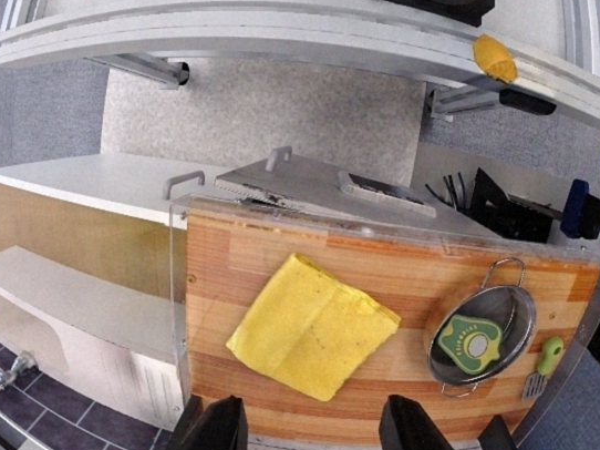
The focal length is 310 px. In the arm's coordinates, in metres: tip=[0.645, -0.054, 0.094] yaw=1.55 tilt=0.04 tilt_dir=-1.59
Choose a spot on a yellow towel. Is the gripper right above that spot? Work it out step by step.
Yellow towel: pixel (317, 308)
Going straight down, the gripper lands at: (319, 278)
Gap right in the picture ≈ 0.000 m
Gap up in the picture ≈ -0.026 m
Picture right, in the arm's axes = (cos(yaw), sin(yaw)) = (cos(1.55), sin(1.55)) = (0.021, 1.000)
Picture up, in the arm's axes = (-sin(yaw), cos(yaw)) = (-1.000, 0.021)
Move = gap right · picture right + gap up · picture up = 0.000 · (0.021, 1.000) + (-0.026) · (-1.000, 0.021) = (0.026, -0.001) m
New position = tip + move = (0.645, -0.054) + (0.026, -0.001) = (0.671, -0.055) m
Distance to move = √(0.026² + (-0.001)²) = 0.026 m
Lined up (within 0.02 m)? 0.026 ≥ 0.02, so no
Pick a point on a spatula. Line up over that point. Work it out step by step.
Spatula: pixel (552, 348)
Going straight down, the gripper lands at: (319, 278)
Gap right in the picture ≈ 0.236 m
Gap up in the picture ≈ -0.089 m
Picture right, in the arm's axes = (cos(yaw), sin(yaw)) = (cos(1.55), sin(1.55)) = (0.021, 1.000)
Picture up, in the arm's axes = (-sin(yaw), cos(yaw)) = (-1.000, 0.021)
Move = gap right · picture right + gap up · picture up = 0.236 · (0.021, 1.000) + (-0.089) · (-1.000, 0.021) = (0.094, 0.234) m
New position = tip + move = (0.645, -0.054) + (0.094, 0.234) = (0.739, 0.180) m
Distance to move = √(0.094² + 0.234²) = 0.252 m
Lined up to begin with (within 0.02 m)? 0.252 ≥ 0.02, so no
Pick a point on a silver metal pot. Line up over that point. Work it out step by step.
Silver metal pot: pixel (513, 313)
Going straight down, the gripper lands at: (319, 278)
Gap right in the picture ≈ 0.177 m
Gap up in the picture ≈ -0.045 m
Picture right, in the arm's axes = (cos(yaw), sin(yaw)) = (cos(1.55), sin(1.55)) = (0.021, 1.000)
Picture up, in the arm's axes = (-sin(yaw), cos(yaw)) = (-1.000, 0.021)
Move = gap right · picture right + gap up · picture up = 0.177 · (0.021, 1.000) + (-0.045) · (-1.000, 0.021) = (0.049, 0.176) m
New position = tip + move = (0.645, -0.054) + (0.049, 0.176) = (0.694, 0.122) m
Distance to move = √(0.049² + 0.176²) = 0.183 m
Lined up to begin with (within 0.02 m)? 0.183 ≥ 0.02, so no
